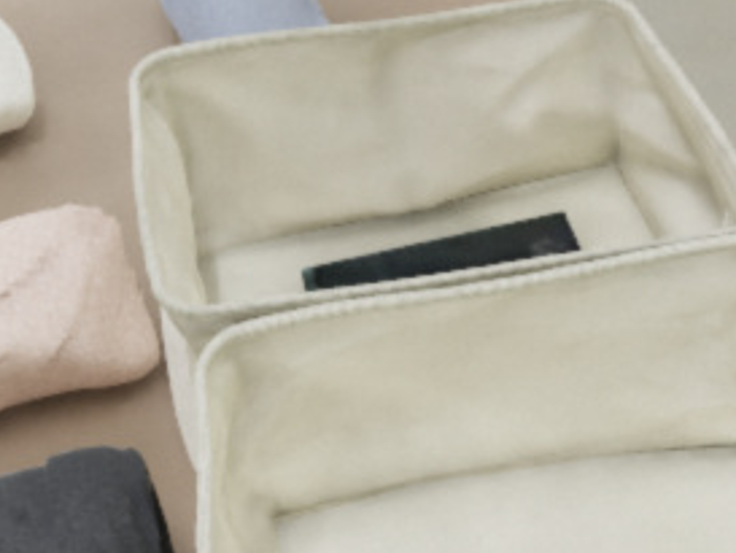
more remote of the beige fabric bin located at <580, 500> and the spot at pixel <438, 101>: The spot at pixel <438, 101>
d(the pink rolled towel located at <55, 325>, the beige fabric bin located at <580, 500>): 281 millimeters
distance from camera to the pink rolled towel located at <55, 325>: 815 millimeters
